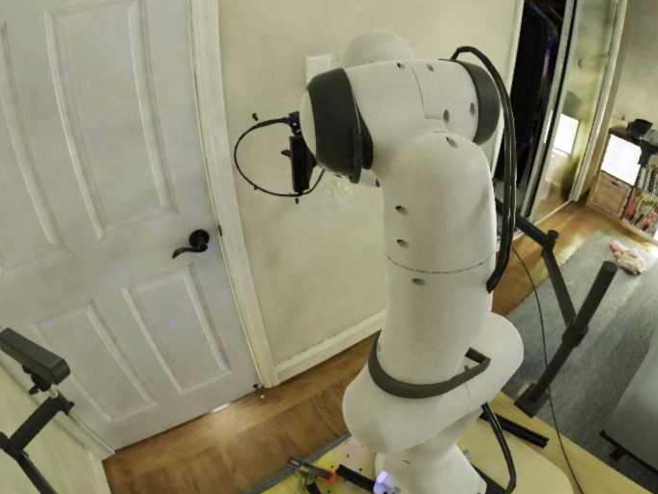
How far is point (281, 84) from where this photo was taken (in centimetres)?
99.1

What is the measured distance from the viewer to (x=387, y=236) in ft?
1.110

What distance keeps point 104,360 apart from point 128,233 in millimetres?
510

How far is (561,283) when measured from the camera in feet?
2.258

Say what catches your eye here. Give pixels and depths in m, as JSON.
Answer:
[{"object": "white door", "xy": [94, 54], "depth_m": 0.687}]

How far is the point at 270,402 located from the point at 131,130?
130.0cm

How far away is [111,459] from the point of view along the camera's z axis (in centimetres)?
135.9

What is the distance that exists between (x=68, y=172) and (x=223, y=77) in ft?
1.567

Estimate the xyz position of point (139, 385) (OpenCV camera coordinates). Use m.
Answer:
(-0.743, 0.547, 1.296)

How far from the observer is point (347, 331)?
181.9 cm

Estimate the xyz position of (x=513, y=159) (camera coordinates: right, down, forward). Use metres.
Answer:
(0.162, -0.075, 0.298)

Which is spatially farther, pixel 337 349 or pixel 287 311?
pixel 337 349

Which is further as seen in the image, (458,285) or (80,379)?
(80,379)

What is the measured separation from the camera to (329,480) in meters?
0.657

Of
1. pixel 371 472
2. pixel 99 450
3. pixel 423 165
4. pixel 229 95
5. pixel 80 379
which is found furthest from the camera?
pixel 99 450

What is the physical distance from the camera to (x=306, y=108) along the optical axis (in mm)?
342

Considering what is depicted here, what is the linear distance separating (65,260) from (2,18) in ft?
2.115

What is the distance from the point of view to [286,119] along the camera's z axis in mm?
729
